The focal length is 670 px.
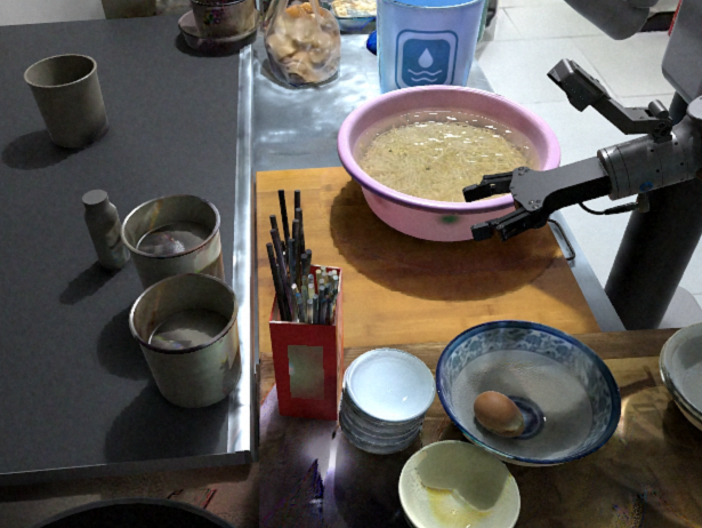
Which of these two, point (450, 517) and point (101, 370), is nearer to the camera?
point (450, 517)

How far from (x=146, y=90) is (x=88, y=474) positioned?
878 mm

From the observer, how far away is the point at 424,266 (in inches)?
40.07

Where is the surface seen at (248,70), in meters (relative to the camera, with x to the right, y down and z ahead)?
(-0.222, -0.417, 1.432)

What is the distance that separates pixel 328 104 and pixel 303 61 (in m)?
0.128

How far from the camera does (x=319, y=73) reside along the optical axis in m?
1.473

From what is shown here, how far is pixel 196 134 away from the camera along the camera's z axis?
125.3 centimetres

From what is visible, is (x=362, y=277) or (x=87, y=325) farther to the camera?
(x=362, y=277)

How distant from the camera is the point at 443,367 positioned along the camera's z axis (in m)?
0.771

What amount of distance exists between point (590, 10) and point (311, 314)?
921 millimetres

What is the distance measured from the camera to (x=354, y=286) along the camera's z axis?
987mm

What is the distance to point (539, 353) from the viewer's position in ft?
2.685

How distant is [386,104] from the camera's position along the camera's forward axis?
1.160 m

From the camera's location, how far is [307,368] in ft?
2.419

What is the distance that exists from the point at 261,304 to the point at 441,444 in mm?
364

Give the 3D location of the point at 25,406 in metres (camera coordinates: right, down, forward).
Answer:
(-0.400, 0.175, 0.800)

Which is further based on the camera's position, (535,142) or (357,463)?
(535,142)
